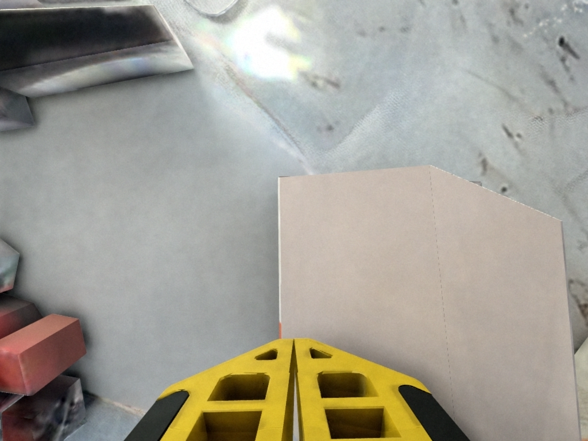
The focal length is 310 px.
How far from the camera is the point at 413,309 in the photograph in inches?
2.94

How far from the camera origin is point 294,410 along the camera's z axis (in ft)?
0.406

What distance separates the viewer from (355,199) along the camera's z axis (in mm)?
90

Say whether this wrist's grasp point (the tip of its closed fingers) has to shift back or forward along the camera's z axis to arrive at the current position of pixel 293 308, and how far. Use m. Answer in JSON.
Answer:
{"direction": "forward", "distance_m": 0.027}

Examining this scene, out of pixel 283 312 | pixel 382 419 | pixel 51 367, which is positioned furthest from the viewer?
pixel 51 367

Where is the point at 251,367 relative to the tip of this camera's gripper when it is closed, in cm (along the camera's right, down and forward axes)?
(-1.0, -0.6, -2.1)

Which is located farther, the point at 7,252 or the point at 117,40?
the point at 7,252

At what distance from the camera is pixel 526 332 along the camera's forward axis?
0.056m

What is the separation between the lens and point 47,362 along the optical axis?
155mm

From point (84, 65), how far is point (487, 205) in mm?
182

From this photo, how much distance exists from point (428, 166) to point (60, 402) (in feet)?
0.710

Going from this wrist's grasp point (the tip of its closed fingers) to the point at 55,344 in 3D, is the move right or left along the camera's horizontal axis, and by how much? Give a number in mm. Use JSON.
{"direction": "left", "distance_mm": 125}

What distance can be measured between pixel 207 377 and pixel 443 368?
0.052 meters

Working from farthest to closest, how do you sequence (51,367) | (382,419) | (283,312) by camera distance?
1. (51,367)
2. (283,312)
3. (382,419)

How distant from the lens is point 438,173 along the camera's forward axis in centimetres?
6.9

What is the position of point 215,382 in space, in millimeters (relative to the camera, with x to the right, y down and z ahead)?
(-17, 34, 65)

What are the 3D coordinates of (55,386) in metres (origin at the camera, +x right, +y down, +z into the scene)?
(-0.134, 0.094, 0.174)

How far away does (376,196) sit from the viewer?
8.4cm

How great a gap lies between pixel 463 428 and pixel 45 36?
21.4 centimetres

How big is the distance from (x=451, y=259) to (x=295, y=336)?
73mm

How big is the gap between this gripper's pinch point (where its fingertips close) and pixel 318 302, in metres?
0.020

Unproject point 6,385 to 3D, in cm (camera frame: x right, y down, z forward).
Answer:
(-13.2, 7.6, 14.2)

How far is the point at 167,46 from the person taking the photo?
0.147 m

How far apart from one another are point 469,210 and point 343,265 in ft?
0.134

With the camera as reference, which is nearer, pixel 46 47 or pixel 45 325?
pixel 46 47

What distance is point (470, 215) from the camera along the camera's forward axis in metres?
0.064

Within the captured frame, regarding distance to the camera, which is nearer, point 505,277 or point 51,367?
point 505,277
